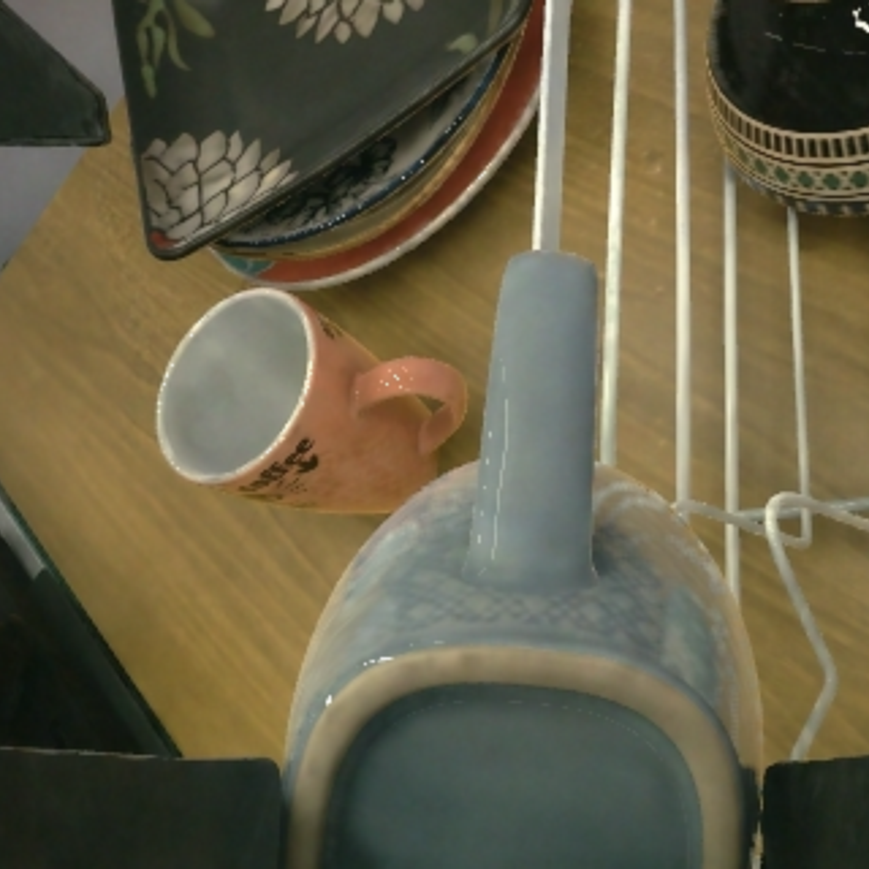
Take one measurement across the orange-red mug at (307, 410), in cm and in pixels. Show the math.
True span ≈ 6.3 cm
Edges: (265, 504), (343, 331)
Apparent span = √((343 − 265)² + (504 − 331)²) = 190 px
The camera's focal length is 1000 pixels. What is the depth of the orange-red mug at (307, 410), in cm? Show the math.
Depth = focal length × true span / apparent span = 1000 × 6.3 / 190 = 33.2 cm
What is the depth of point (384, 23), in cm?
41.7
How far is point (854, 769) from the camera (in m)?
0.08
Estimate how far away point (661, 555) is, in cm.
12.3
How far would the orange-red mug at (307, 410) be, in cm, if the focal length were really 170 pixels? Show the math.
Depth = focal length × true span / apparent span = 170 × 6.3 / 190 = 5.6 cm
